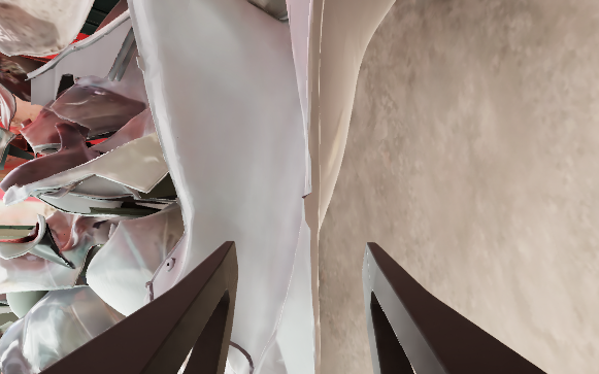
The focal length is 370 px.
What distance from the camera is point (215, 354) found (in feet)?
0.311

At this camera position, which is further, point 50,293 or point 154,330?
point 50,293

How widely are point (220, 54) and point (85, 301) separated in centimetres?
73.2

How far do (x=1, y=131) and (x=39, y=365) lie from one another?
54.1cm

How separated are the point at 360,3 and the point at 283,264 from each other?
9.70 inches

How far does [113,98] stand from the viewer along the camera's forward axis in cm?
85.6

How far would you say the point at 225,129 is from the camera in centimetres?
37.7

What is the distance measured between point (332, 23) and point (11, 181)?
63.5 cm

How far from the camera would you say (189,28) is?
0.339 metres

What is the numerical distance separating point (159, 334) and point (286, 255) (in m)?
0.299

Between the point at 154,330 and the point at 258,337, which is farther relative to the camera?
the point at 258,337

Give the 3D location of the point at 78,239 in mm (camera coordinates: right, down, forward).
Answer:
(-474, 113, 776)

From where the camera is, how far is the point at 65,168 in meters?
0.663

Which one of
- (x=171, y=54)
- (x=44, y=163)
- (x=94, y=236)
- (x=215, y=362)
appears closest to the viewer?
(x=215, y=362)

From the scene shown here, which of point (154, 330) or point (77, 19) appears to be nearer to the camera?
point (154, 330)

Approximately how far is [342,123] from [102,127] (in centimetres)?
77.6

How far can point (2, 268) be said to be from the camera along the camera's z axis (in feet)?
2.550

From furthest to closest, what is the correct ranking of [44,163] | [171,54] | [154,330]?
[44,163] > [171,54] > [154,330]

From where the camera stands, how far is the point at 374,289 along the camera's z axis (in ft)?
0.319

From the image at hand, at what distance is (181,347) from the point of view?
68mm

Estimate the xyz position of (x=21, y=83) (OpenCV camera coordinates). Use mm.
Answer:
(-686, -254, 894)

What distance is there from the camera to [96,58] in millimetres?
806

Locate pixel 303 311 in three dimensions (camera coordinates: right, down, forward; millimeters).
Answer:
(2, 71, 207)
